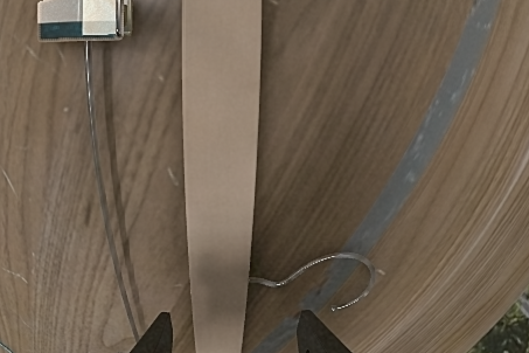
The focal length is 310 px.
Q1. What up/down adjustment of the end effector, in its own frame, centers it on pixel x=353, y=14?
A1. 108 millimeters up

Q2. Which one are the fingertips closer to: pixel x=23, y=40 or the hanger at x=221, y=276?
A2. the hanger at x=221, y=276

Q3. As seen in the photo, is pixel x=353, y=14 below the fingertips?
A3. no

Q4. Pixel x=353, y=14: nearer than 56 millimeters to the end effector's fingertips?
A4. no

